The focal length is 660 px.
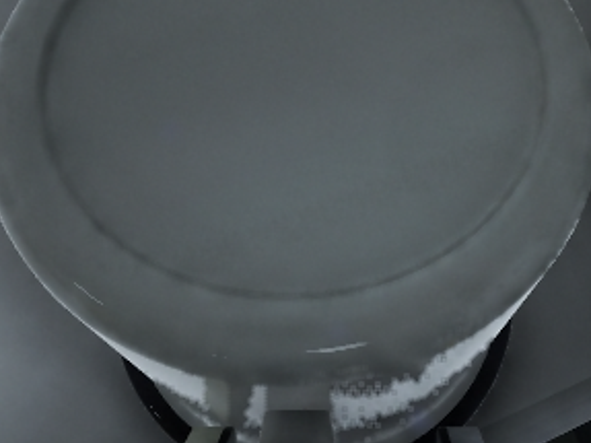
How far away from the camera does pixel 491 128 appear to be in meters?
0.080

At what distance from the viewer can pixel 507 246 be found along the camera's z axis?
0.237ft

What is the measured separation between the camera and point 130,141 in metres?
0.082

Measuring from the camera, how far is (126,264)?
7.4 cm

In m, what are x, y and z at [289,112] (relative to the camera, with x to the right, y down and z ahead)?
(-0.001, -0.013, 0.083)

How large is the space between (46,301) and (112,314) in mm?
97

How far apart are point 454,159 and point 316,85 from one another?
0.065 ft

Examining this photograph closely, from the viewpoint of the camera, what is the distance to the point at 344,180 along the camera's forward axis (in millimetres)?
78

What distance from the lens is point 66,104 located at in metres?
0.085

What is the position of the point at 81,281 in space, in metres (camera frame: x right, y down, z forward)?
(-0.023, 0.007, 0.074)

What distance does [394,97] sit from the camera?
8.3cm

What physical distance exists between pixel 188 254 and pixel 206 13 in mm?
35

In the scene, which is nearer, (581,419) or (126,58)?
(126,58)

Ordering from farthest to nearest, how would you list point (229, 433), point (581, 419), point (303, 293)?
point (581, 419) > point (229, 433) > point (303, 293)

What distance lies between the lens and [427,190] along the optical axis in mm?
77

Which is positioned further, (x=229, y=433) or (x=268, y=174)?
(x=229, y=433)

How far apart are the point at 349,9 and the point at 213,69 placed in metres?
0.020

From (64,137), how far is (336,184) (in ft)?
0.109

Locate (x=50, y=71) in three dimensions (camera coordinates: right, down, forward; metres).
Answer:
(-0.030, -0.019, 0.088)

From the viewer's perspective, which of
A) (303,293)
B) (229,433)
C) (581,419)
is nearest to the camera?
(303,293)

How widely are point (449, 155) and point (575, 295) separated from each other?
93 mm

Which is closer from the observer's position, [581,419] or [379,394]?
[379,394]

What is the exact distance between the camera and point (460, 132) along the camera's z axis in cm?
8.0
